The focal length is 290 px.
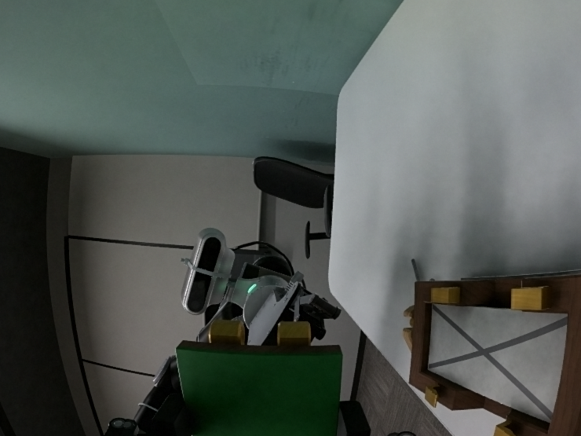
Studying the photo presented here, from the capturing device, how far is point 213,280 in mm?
286

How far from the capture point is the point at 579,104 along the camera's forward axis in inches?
4.51

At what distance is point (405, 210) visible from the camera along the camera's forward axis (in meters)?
0.40

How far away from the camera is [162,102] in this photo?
0.94m

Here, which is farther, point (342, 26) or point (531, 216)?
point (342, 26)

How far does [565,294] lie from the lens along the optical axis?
7.9 centimetres

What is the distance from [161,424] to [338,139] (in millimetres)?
813

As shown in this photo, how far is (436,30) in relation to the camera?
28.7 cm

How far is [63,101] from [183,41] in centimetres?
68.7

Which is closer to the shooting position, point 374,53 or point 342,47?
point 374,53

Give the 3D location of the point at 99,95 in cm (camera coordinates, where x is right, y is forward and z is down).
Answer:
(-68.8, 80.9, -44.0)

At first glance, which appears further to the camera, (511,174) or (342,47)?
(342,47)

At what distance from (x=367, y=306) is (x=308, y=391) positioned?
46.5 centimetres

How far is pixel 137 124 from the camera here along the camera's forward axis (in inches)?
47.71

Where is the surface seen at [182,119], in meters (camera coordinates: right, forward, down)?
(-0.483, 1.171, -0.438)

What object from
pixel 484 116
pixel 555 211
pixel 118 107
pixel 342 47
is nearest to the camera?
pixel 555 211

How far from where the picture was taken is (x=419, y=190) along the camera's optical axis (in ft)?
1.17

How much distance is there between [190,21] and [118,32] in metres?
0.18

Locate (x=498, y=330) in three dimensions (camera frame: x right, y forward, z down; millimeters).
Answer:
(119, 125, 64)

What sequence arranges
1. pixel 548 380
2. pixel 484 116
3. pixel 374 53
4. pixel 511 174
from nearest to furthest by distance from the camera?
pixel 548 380
pixel 511 174
pixel 484 116
pixel 374 53

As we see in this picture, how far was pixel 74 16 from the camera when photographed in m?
0.36

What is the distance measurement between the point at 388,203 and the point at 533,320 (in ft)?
1.21

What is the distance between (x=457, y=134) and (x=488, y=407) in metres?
0.27
